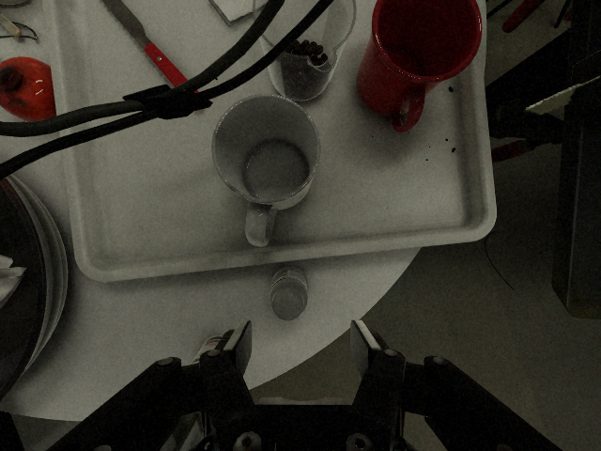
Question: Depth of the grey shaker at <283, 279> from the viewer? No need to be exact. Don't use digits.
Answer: twenty-three centimetres

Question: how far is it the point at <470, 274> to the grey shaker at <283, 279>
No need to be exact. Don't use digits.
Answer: one hundred nine centimetres

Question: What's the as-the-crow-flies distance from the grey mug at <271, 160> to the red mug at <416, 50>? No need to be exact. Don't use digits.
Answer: twenty centimetres

